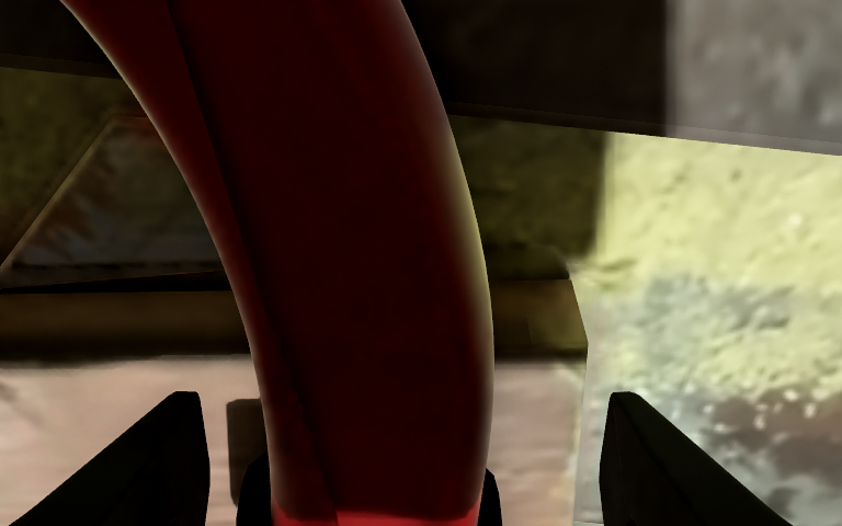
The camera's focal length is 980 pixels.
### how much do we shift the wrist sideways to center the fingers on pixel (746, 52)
Just about 0.040 meters to the right.

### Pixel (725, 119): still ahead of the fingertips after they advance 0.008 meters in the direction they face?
yep

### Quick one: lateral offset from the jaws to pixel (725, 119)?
Should be 0.038 meters to the right.

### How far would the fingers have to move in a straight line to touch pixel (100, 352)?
About 0.045 meters straight-line.

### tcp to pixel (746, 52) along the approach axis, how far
About 0.022 meters along the axis.

